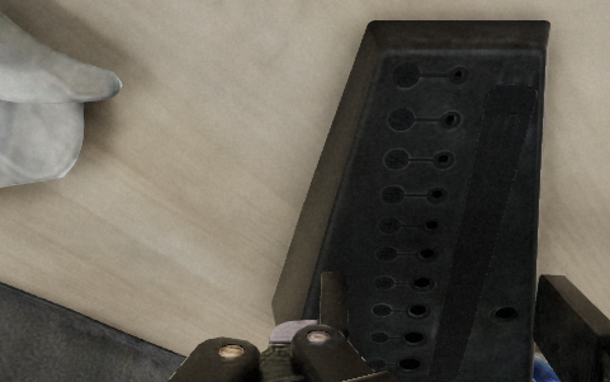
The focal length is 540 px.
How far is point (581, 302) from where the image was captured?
0.136 m

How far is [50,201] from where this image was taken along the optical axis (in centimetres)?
25.7

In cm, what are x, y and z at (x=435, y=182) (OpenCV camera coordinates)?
(4.8, -0.3, 19.6)

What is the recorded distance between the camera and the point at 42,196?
0.255 meters

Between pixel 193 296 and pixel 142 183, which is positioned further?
pixel 193 296

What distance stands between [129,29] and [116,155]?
0.217 feet

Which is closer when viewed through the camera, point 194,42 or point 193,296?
point 194,42

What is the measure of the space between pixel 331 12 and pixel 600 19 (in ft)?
0.276

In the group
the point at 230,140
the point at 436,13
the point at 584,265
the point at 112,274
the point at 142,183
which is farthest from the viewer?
the point at 112,274

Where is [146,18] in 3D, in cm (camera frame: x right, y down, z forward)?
(-5.2, -5.7, 17.7)

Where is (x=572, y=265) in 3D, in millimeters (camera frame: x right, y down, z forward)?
(137, 38, 273)

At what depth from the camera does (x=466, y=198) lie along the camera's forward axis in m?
0.199

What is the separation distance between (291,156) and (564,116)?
106 mm

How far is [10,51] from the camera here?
0.517 ft

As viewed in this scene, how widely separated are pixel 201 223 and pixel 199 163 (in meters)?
0.045

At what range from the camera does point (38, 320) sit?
1.087ft

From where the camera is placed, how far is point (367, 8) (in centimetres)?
16.9

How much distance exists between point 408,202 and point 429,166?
0.059 feet

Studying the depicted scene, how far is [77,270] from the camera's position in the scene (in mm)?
307

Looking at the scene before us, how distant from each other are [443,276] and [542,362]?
0.416 feet

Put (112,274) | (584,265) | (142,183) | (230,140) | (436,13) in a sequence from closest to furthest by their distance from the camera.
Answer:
(436,13), (230,140), (142,183), (584,265), (112,274)

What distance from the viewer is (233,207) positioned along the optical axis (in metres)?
0.252

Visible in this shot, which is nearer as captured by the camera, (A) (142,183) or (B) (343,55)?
(B) (343,55)
